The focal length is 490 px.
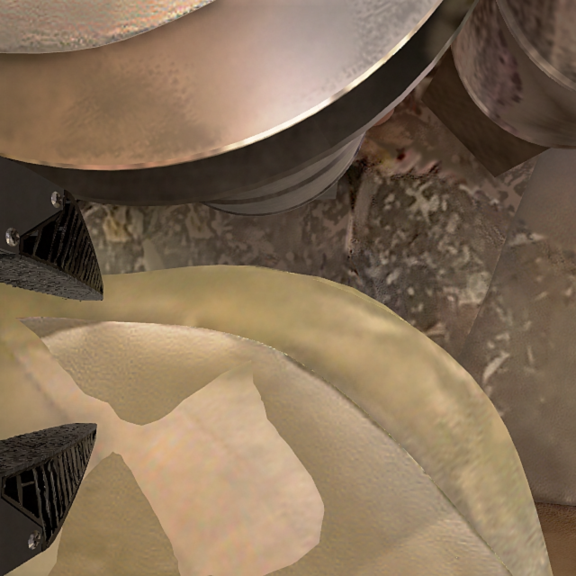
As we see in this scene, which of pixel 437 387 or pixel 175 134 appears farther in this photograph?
pixel 175 134

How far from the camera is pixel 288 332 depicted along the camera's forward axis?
0.21m

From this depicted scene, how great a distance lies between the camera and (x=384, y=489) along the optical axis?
0.621 ft

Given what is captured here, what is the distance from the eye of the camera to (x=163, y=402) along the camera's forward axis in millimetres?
210

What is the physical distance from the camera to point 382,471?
189 millimetres

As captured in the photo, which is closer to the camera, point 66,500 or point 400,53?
point 66,500

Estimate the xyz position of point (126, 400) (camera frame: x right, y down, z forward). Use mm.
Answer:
(-69, 48, 212)

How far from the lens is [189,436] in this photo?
0.673 feet

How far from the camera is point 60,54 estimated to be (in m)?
0.23

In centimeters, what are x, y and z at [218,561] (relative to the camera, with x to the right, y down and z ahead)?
(-2.8, 11.0, 19.8)

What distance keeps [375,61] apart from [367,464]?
0.18 m

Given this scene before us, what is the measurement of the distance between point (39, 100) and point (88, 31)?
0.129 feet

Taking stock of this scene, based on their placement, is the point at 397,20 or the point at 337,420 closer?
the point at 337,420

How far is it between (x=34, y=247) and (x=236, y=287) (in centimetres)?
10.1

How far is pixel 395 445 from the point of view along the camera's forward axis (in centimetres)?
18.6

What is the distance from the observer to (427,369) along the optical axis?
207mm

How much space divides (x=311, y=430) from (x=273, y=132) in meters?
0.14

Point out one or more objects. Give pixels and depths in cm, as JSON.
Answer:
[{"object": "pale yellow disc", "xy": [364, 467], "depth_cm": 19.1}]
